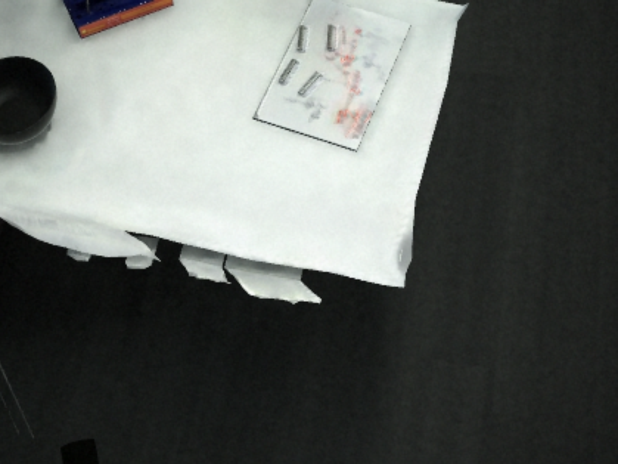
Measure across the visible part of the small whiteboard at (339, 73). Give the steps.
Real size ≈ 19.5 cm
Edge pixels: (286, 51), (381, 92)
Apparent size = √((381 − 286)² + (92 − 51)²) = 103 px
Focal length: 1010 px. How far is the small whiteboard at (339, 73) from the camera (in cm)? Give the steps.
Depth = focal length × real size ÷ apparent size = 1010 × 19.5 ÷ 103 = 191.2 cm
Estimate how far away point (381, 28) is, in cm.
187.4
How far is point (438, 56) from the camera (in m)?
1.83
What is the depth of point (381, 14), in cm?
189.9
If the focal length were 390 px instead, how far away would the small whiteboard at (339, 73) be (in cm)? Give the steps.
Depth = focal length × real size ÷ apparent size = 390 × 19.5 ÷ 103 = 73.8 cm
